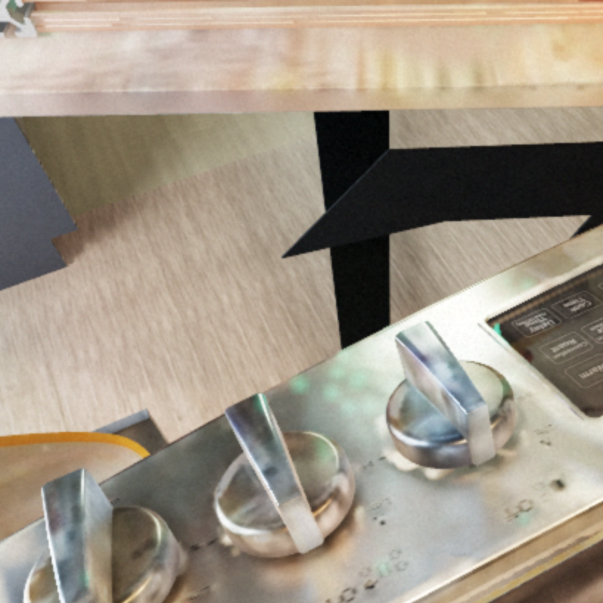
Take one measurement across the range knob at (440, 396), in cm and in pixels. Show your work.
Physical span: about 5.1 cm
Edge pixels: (395, 387), (517, 413)
Span in the image = sqrt((517 - 395)^2 + (413 - 387)^2) = 125 px
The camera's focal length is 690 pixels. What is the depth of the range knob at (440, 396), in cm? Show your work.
Depth = focal length * physical span / span in the image = 690 * 5.1 / 125 = 28.2 cm
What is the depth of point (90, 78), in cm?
46.4
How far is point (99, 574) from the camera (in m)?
0.221
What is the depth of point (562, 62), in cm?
47.2
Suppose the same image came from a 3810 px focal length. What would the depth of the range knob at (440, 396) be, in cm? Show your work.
Depth = focal length * physical span / span in the image = 3810 * 5.1 / 125 = 155.4 cm
